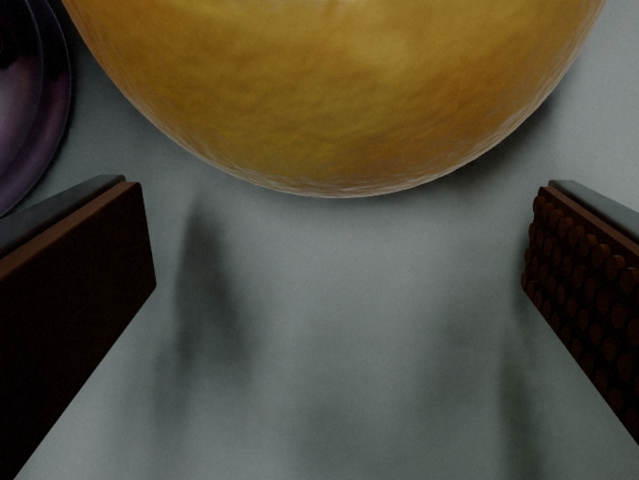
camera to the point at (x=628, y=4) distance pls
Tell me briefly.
The point at (x=628, y=4) sits about 128 mm away.
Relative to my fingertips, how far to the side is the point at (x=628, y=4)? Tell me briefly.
Around 71 mm right.
